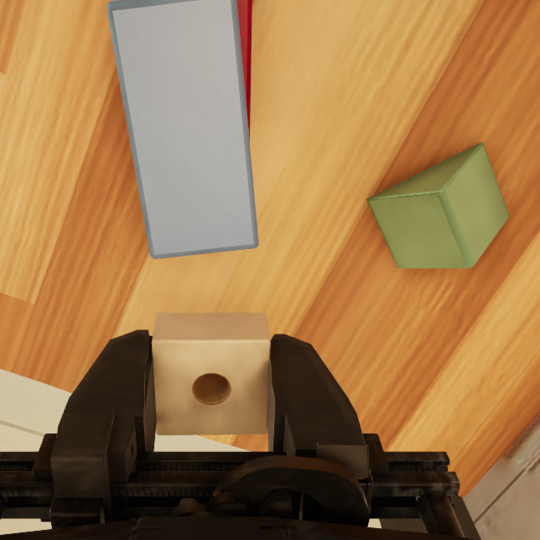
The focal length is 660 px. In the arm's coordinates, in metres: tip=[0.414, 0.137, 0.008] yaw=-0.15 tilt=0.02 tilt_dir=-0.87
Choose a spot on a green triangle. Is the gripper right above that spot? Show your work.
Green triangle: pixel (456, 205)
Going straight down, the gripper lands at: (211, 269)
Error right in the image: about 0.074 m
Error up in the image: about 0.029 m
Image right, in the arm's axes = (cos(yaw), sin(yaw)) = (cos(-0.15), sin(-0.15)) = (0.989, -0.149)
Image up, in the arm's axes = (-sin(yaw), cos(yaw)) = (0.149, 0.989)
Move = error right * image right + error up * image up = 0.074 * (0.989, -0.149) + 0.029 * (0.149, 0.989) = (0.078, 0.018) m
Target = tip + move = (0.414, 0.137) + (0.078, 0.018) = (0.492, 0.155) m
Length of the move = sqrt(0.078^2 + 0.018^2) = 0.080 m
Lined up (within 0.02 m)? 0.080 >= 0.02, so no
